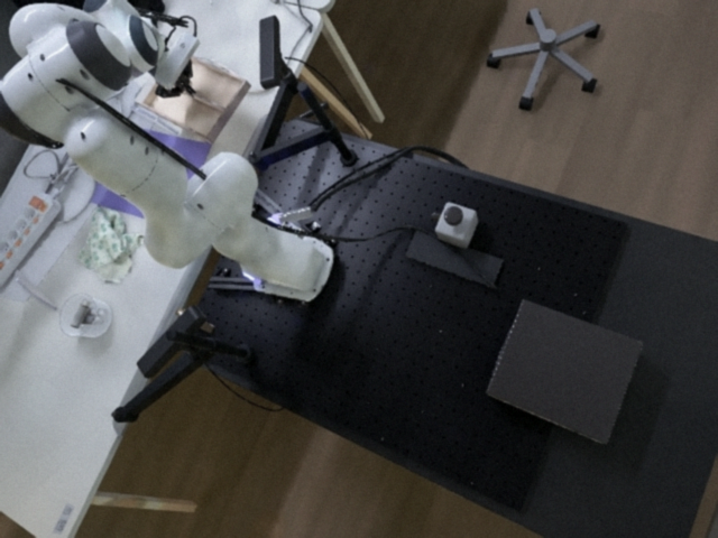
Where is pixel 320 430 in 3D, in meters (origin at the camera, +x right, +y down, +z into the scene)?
(-0.139, 0.583, 2.087)

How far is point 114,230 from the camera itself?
5.411ft

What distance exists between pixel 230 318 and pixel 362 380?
14.93 inches

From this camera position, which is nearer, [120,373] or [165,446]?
[120,373]

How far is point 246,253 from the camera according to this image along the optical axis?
4.008ft

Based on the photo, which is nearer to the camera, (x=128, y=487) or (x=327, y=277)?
(x=327, y=277)

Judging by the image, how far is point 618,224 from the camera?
1.265m

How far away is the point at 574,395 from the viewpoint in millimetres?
1129

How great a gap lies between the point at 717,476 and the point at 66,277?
2.002m

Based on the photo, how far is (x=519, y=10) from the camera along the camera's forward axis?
7.541ft

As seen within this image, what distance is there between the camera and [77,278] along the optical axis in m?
1.648

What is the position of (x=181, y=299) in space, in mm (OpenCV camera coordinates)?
(-475, 82, 1550)

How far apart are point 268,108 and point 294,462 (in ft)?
4.049

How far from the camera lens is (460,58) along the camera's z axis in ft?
7.592

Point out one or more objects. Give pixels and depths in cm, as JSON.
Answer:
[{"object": "clear bowl", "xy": [101, 309], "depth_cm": 154.5}, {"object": "green patterned cloth", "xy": [107, 232], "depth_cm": 159.9}]

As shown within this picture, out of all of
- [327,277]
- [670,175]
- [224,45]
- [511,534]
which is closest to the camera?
[327,277]

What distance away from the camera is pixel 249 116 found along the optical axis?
163.3 cm

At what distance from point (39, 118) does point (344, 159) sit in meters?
0.752
